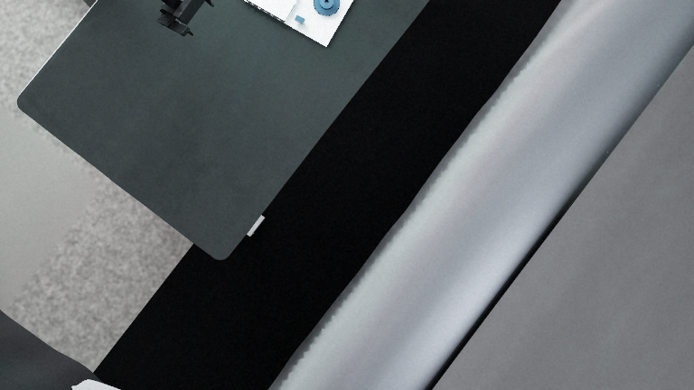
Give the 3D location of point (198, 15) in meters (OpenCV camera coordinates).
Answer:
(-0.346, -0.418, 2.612)

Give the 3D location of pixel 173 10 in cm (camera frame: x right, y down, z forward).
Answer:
(-35.3, -37.7, 228.9)

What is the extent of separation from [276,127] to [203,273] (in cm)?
85.0

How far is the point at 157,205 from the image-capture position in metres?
2.585

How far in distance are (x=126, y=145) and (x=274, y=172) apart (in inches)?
13.68

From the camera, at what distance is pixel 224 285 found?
3.312 meters

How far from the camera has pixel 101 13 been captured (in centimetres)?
260.9

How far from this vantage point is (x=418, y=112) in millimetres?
3355

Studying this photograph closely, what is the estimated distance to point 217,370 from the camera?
10.823 ft

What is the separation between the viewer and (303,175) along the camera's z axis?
333.5 cm

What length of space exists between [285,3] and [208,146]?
37.7cm

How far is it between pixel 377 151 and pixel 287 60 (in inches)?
31.12

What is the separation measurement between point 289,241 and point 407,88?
1.888ft

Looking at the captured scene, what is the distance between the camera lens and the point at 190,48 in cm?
260.7

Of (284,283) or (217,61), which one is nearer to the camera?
(217,61)

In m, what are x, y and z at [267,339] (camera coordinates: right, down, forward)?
(-0.236, 0.428, 3.308)

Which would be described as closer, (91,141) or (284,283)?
(91,141)

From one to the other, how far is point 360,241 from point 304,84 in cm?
83.4

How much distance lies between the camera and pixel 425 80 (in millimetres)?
3361

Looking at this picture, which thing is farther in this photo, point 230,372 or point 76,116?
point 230,372

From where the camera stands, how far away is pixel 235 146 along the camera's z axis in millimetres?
2596
